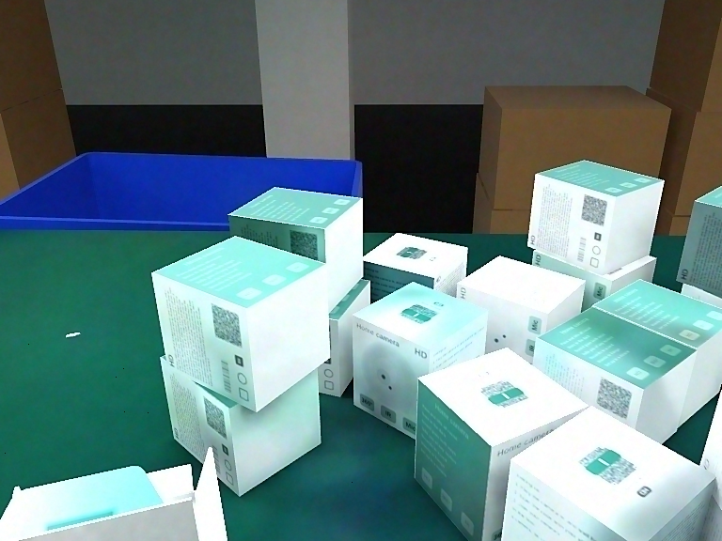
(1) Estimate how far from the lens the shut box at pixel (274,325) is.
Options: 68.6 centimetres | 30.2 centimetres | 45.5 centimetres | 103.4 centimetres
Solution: 45.5 centimetres
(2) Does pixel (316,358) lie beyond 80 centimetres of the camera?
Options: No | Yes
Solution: No
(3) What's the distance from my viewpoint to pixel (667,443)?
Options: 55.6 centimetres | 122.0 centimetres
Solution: 55.6 centimetres
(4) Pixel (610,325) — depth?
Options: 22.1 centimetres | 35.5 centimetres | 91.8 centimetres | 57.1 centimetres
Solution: 57.1 centimetres
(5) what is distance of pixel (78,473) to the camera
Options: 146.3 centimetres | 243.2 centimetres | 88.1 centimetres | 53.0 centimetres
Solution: 53.0 centimetres
